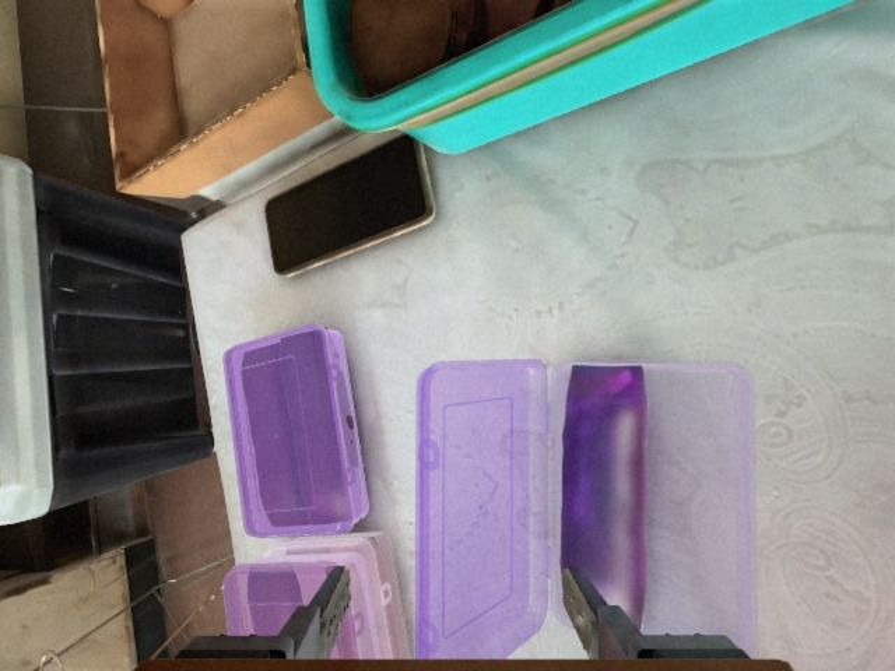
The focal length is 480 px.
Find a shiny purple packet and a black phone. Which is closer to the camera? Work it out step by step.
Shiny purple packet: pixel (590, 543), depth ~ 27.1 cm
Black phone: pixel (368, 210), depth ~ 36.7 cm
Comparison: 27.1 < 36.7
Answer: shiny purple packet
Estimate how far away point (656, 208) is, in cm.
29.0
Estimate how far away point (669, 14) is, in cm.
23.0
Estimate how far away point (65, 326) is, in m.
1.01
